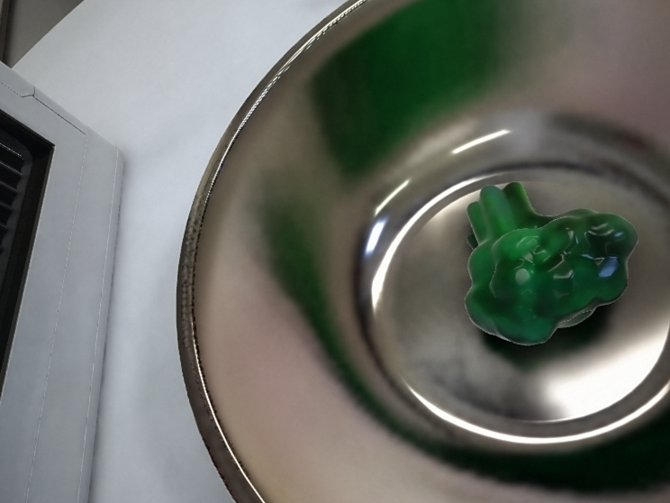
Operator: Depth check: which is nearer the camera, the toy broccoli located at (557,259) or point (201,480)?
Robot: The toy broccoli located at (557,259)
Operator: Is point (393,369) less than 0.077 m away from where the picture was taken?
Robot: No
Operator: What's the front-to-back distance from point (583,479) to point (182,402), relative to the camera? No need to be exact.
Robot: 0.08 m
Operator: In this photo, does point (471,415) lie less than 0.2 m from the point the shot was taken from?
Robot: Yes
